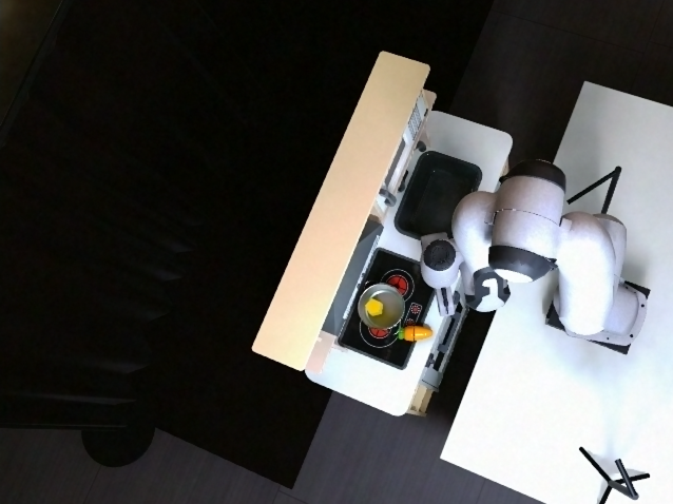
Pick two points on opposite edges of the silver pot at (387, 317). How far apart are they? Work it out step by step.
Real span ≈ 12.1 cm
Edges: (374, 329), (389, 284)
Span in the image = √((389 − 374)² + (329 − 284)²) = 47 px
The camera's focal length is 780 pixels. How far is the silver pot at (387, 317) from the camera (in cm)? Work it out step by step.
Depth = focal length × real span / span in the image = 780 × 12.1 / 47 = 200.8 cm
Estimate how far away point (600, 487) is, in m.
1.968
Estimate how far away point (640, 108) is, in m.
2.178
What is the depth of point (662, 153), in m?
2.140
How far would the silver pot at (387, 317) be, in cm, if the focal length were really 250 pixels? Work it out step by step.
Depth = focal length × real span / span in the image = 250 × 12.1 / 47 = 64.4 cm
